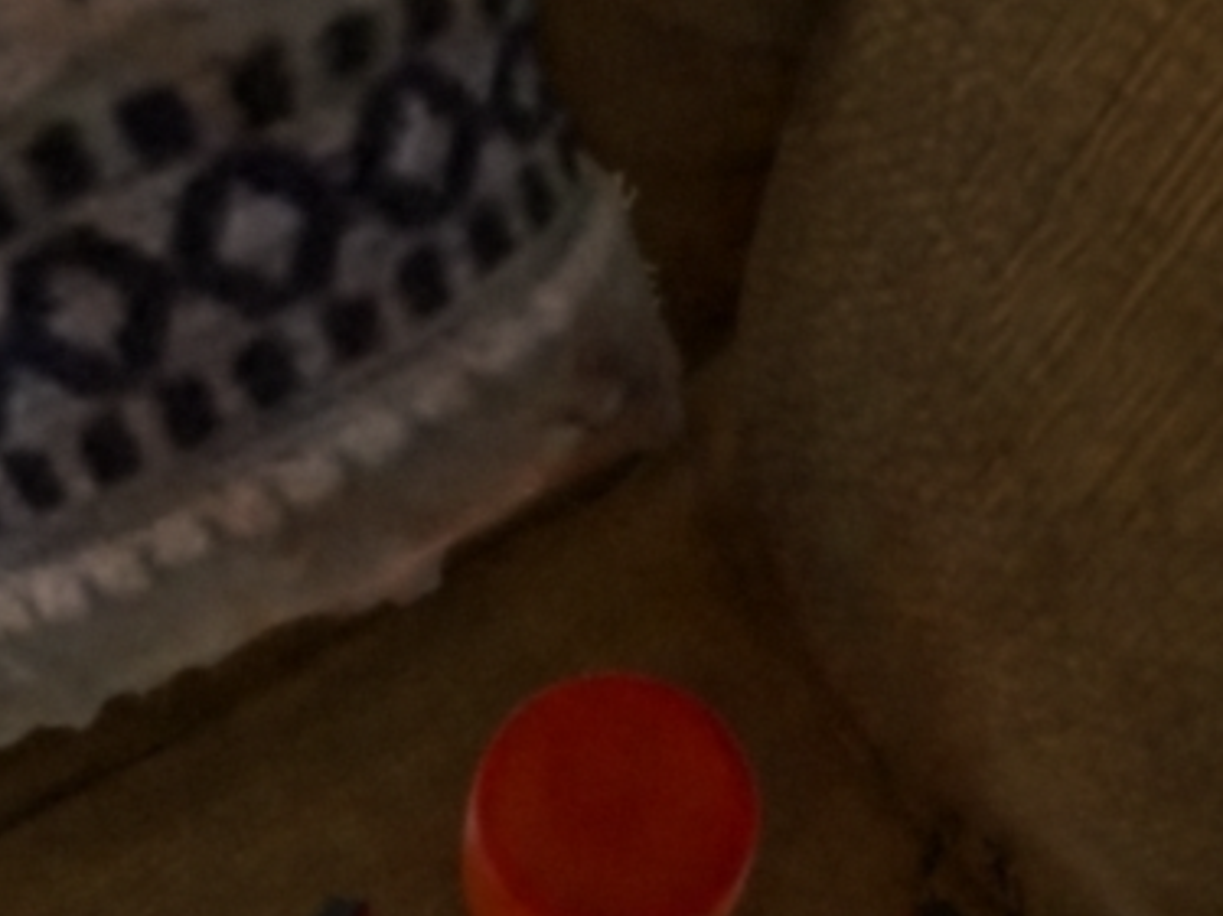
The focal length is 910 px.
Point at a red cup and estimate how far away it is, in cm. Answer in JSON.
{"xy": [644, 862], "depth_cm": 17.3}
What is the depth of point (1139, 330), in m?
0.146
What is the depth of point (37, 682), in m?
0.212
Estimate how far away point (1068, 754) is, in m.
0.179
